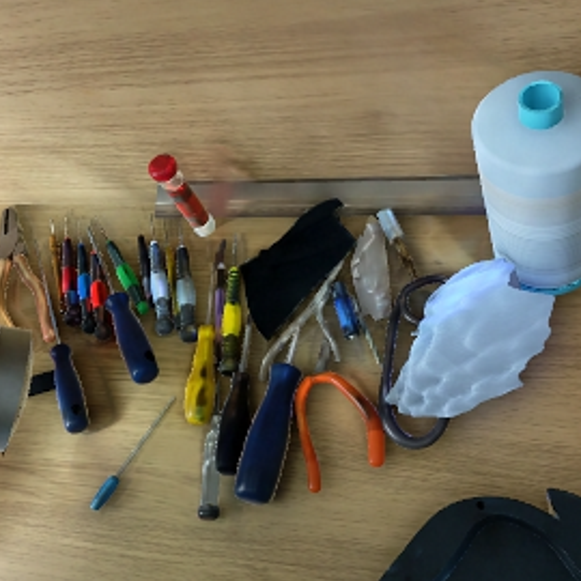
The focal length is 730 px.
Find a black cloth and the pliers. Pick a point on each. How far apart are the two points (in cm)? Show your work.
Black cloth: pixel (315, 248), depth ≈ 61.1 cm
Pliers: pixel (9, 244), depth ≈ 71.6 cm
Offset across the image ≈ 29.6 cm
Depth offset = 71.6 - 61.1 = 10.5 cm
Total distance = √(offset across the image² + depth offset²) = √(29.6² + 10.5²) = 31.4 cm
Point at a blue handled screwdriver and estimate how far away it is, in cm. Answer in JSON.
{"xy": [134, 338], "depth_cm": 59.6}
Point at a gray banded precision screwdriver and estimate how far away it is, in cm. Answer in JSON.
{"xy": [186, 274], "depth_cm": 63.3}
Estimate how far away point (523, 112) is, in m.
0.42
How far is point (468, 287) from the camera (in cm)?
51.2
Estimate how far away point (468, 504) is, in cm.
43.1
